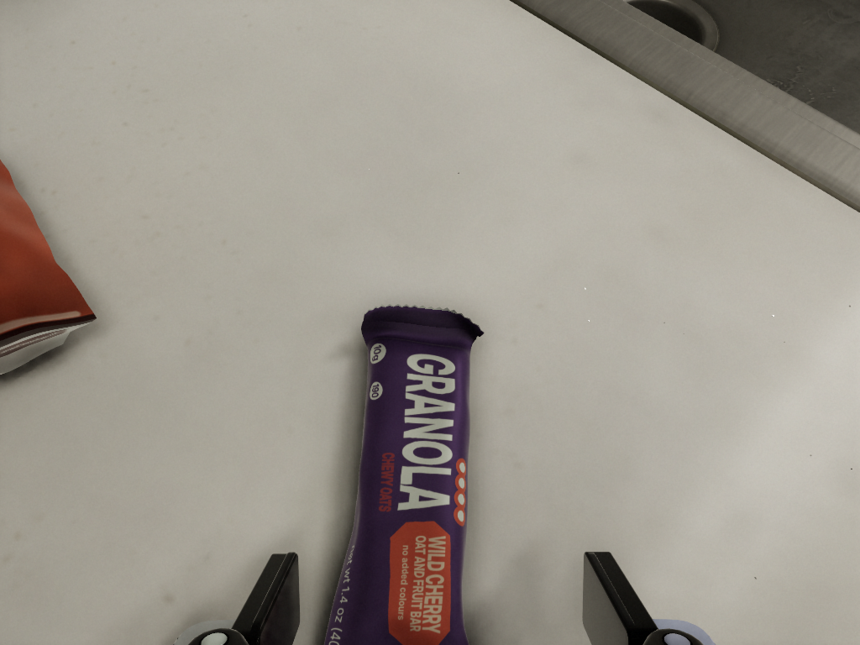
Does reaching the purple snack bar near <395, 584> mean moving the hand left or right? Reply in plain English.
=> Pretty sure it's left.
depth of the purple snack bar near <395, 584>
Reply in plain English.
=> The purple snack bar near <395, 584> sits about 7.0 in away.
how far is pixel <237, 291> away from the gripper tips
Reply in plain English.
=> 5.5 in away.
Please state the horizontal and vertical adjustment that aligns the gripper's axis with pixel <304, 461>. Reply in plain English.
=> The sideways and vertical offset from the gripper's axis to pixel <304, 461> is 1.9 in to the left and 0.7 in up.
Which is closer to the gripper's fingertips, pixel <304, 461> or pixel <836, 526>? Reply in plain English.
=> Pixel <304, 461> is the nearer one.
